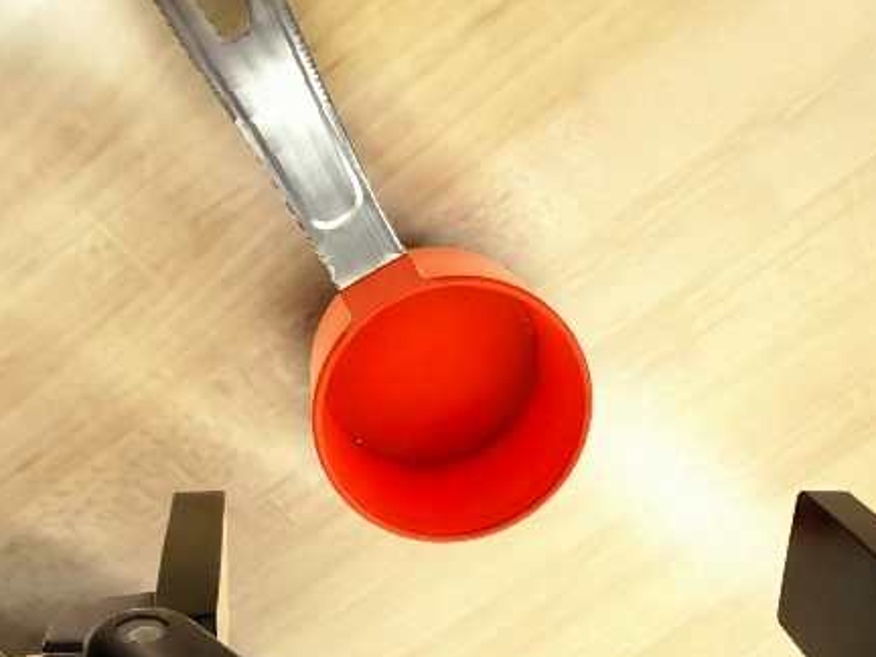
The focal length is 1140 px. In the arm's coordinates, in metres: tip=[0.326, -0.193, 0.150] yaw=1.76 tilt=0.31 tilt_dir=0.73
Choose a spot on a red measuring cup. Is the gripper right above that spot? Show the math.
Red measuring cup: at (475, 406)
Where the gripper would land: (372, 281)
Gap right in the image ≈ 0.021 m
Gap up in the image ≈ -0.026 m
Image right, in the arm's axes = (cos(yaw), sin(yaw)) = (cos(1.76), sin(1.76)) = (-0.188, 0.982)
Image up, in the arm's axes = (-sin(yaw), cos(yaw)) = (-0.982, -0.188)
Move = gap right × image right + gap up × image up = 0.021 × (-0.188, 0.982) + (-0.026) × (-0.982, -0.188) = (0.022, 0.026) m
Goal = tip + move = (0.326, -0.193) + (0.022, 0.026) = (0.348, -0.167) m
Length of the move = √(0.022² + 0.026²) = 0.034 m
Lined up (within 0.02 m)? 0.034 ≥ 0.02, so no
